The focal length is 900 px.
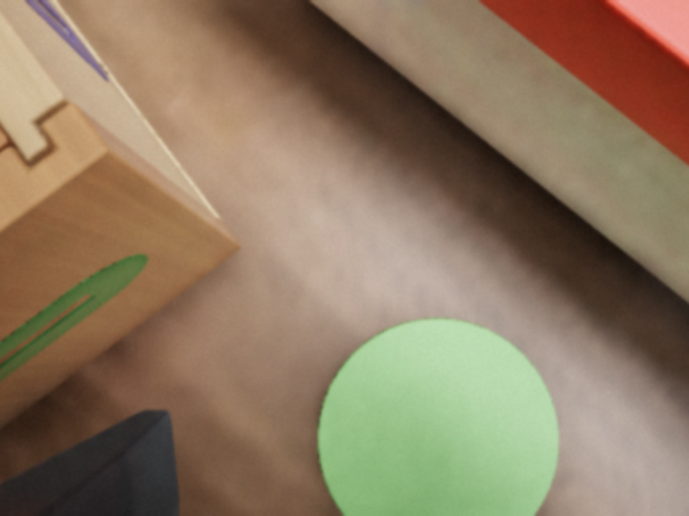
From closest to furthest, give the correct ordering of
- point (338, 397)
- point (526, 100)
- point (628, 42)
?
1. point (628, 42)
2. point (526, 100)
3. point (338, 397)

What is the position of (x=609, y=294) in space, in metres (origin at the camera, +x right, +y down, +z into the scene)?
(0.049, 0.007, 0.166)

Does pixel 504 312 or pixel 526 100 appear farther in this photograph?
pixel 504 312

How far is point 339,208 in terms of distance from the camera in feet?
0.556

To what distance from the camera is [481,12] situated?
0.117m

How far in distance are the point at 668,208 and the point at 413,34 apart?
48 millimetres

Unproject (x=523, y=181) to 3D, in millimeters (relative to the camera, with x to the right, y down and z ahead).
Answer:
(34, -14, 169)

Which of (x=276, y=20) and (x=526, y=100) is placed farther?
(x=276, y=20)

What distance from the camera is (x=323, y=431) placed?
16.2 centimetres

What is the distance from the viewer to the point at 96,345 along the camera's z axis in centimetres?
15.8

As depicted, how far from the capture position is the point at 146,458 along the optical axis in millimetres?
85

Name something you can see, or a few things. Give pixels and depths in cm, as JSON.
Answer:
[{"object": "green disc", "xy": [481, 453], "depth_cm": 16.1}]

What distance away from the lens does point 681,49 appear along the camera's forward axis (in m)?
0.089

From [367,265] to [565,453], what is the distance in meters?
0.050

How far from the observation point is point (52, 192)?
83mm

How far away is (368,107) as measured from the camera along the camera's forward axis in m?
0.171

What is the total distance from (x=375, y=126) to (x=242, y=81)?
0.027 metres

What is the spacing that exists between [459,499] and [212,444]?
1.81 inches
